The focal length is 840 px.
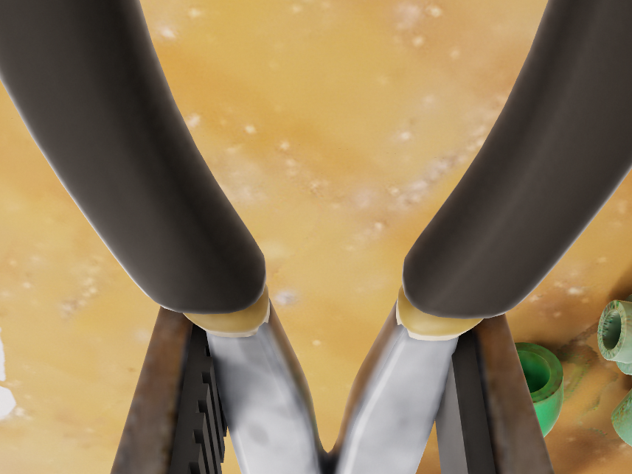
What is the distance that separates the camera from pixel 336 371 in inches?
12.28

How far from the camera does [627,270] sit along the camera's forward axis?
0.277 metres

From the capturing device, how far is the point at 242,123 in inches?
9.55

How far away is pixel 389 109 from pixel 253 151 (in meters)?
0.042

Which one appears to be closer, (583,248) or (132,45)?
(132,45)

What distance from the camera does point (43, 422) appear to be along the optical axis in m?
0.333

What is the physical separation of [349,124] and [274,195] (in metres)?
0.035

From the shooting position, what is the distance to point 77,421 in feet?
1.092

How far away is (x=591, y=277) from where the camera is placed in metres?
0.279

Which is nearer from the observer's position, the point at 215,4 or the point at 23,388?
the point at 215,4

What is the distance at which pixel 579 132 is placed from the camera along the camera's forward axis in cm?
7.9

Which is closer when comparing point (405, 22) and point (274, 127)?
point (405, 22)

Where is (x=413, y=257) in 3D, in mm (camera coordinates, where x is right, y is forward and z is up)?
(11, 99, -2)

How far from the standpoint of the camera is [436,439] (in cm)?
33.7

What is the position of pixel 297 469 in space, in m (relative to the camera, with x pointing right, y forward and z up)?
(-0.003, 0.122, -0.033)

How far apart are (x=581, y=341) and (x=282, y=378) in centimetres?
21.6

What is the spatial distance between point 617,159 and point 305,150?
0.563 ft

